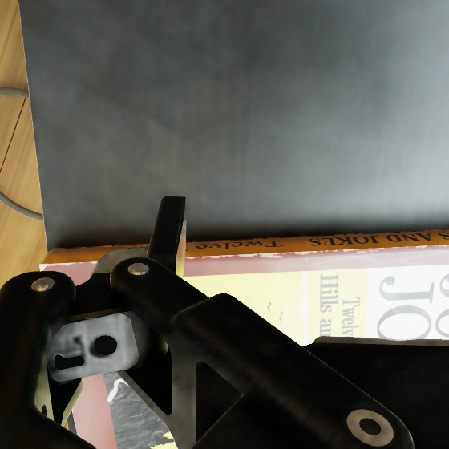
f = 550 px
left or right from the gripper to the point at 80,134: left
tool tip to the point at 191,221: 5.5 cm
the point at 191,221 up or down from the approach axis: down
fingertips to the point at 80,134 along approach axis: 2.8 cm
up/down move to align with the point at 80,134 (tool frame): 1.6 cm up
